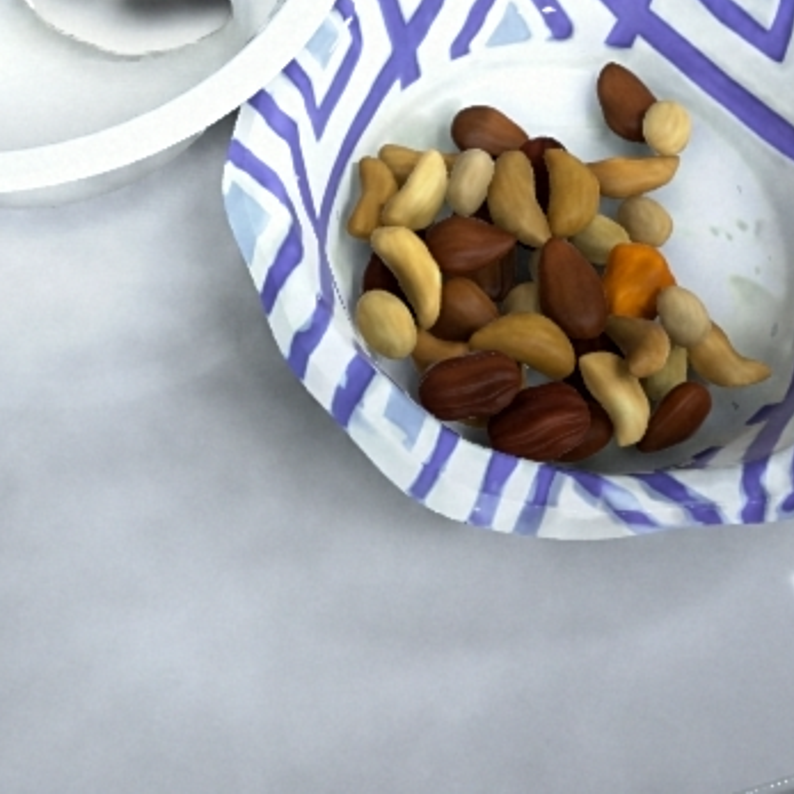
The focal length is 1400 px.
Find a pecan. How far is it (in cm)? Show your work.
Location: (493, 385)
Endpoints: (418, 393), (521, 377)
Size in the image = sqrt((521 - 418)^2 + (393 - 377)^2) = 104 px
Actual size ≈ 2.1 cm
Distance = focal length * actual size / size in the image = 1400 * 2.1 / 104 = 28.3 cm
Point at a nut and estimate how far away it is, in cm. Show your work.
Location: (378, 312)
Endpoints: (386, 293), (386, 358)
Size in the image = 358 - 293 = 65 px
Actual size ≈ 1.4 cm
Distance = focal length * actual size / size in the image = 1400 * 1.4 / 65 = 30.2 cm
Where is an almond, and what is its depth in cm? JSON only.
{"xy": [625, 113], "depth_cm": 32.4}
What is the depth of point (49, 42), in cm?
34.6
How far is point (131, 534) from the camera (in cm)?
28.7
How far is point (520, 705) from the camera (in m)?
0.27
